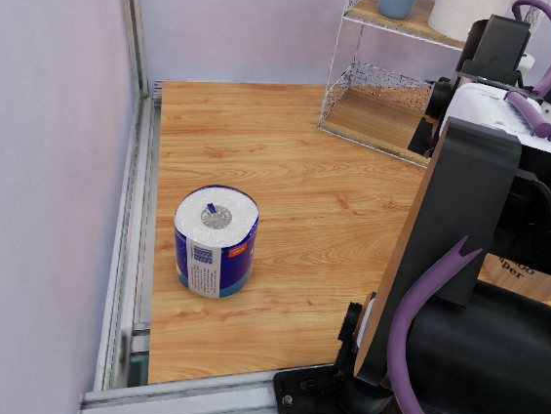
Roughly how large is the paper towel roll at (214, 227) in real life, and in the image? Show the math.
Physical size: about 15.3 cm
Endpoints: (205, 296), (220, 185)
Size in pixels = sqrt((220 - 205)^2 + (296 - 185)^2) = 112 px
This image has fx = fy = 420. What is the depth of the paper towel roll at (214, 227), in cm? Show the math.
Depth = focal length * physical size / size in pixels = 420 * 15.3 / 112 = 57.4 cm
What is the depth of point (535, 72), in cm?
120.7
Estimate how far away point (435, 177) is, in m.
0.17
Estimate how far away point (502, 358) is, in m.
0.16
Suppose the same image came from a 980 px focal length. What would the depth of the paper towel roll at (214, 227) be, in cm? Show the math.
Depth = focal length * physical size / size in pixels = 980 * 15.3 / 112 = 133.9 cm
